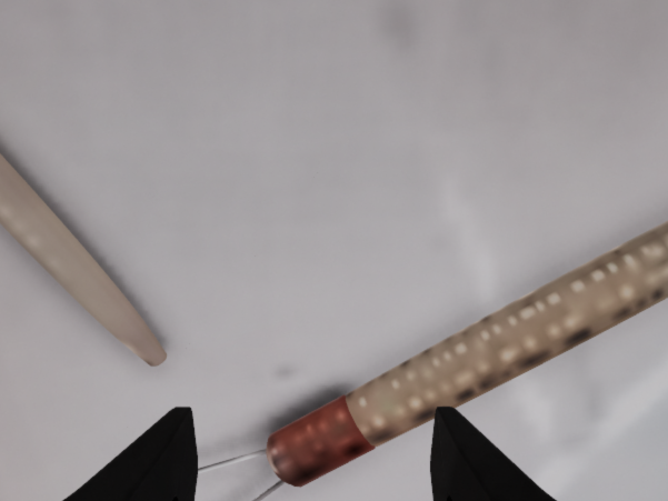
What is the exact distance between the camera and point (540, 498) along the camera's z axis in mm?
78

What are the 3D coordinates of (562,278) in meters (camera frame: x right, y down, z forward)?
(0.080, 0.010, 0.232)

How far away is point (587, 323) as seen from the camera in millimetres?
226

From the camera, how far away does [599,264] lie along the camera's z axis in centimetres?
22.7

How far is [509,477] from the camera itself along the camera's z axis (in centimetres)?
8.3

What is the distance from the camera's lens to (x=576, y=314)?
0.225 meters

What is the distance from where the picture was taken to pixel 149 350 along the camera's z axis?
230mm

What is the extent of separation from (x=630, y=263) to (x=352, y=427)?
0.363ft

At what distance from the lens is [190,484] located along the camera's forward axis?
11.0 cm

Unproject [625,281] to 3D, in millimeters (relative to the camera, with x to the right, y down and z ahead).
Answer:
(97, 11, 223)

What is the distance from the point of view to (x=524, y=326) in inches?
8.98

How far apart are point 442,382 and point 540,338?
37mm

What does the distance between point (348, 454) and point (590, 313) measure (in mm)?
99

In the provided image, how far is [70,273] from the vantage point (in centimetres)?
21.4

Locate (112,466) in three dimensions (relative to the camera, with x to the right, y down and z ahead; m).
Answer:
(-0.029, 0.028, 0.086)
